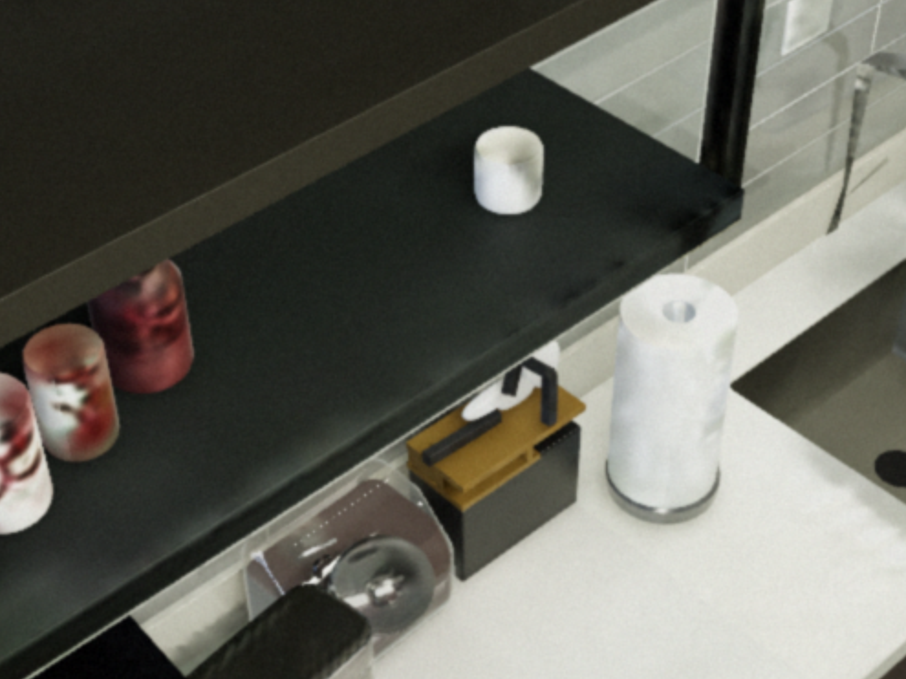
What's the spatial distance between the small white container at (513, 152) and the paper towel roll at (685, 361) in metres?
0.48
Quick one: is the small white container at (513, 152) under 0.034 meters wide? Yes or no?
no
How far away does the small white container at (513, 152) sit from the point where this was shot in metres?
1.75
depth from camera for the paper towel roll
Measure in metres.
2.11
